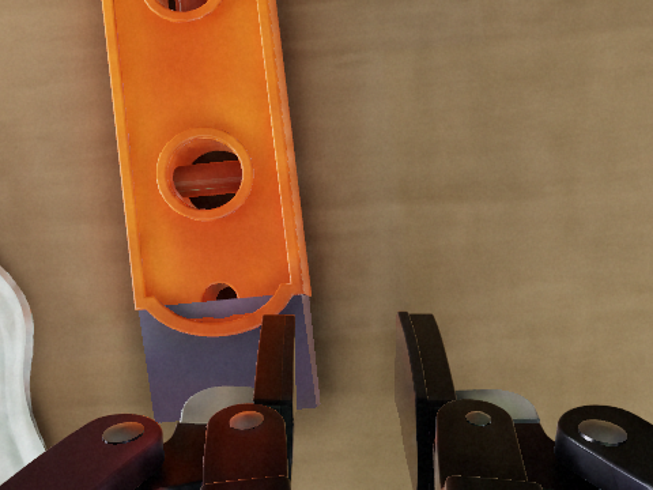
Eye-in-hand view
As far as I can tell, the point at [387, 206] is 0.245 m from the camera.
The photo places the point at [442, 53] at a depth of 0.248 m.
From the point at [241, 115] to the point at [348, 236] it is 0.044 m.
The point at [241, 115] is at a depth of 0.230 m.
As the crow flies, the point at [387, 206] to the point at [442, 53] is 0.045 m.
The camera is separated from the point at [543, 46] by 0.249 m.
